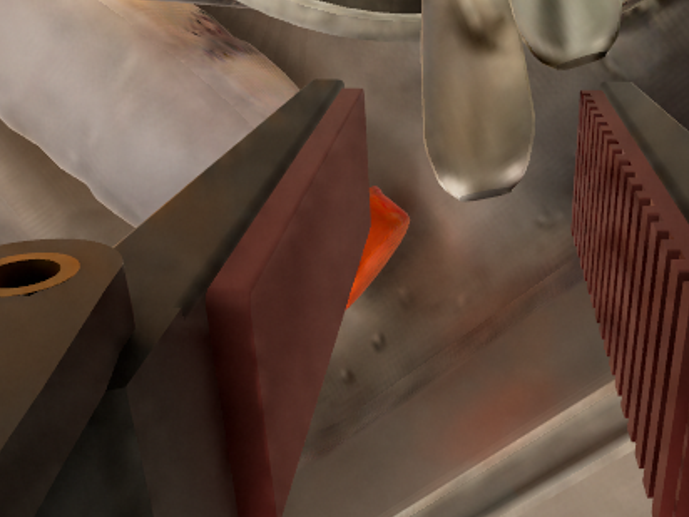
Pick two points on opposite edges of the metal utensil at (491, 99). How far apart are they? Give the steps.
Actual span ≈ 1.6 cm
Edges: (423, 99), (531, 99)
Span in the image = 531 − 423 = 108 px
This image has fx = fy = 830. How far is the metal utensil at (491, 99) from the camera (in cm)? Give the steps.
Depth = focal length × actual span / span in the image = 830 × 1.6 / 108 = 12.3 cm
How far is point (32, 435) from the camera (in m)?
0.034
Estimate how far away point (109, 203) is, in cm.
25.1
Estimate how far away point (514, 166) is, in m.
0.115
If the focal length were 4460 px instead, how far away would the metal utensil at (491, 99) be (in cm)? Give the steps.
Depth = focal length × actual span / span in the image = 4460 × 1.6 / 108 = 66.1 cm
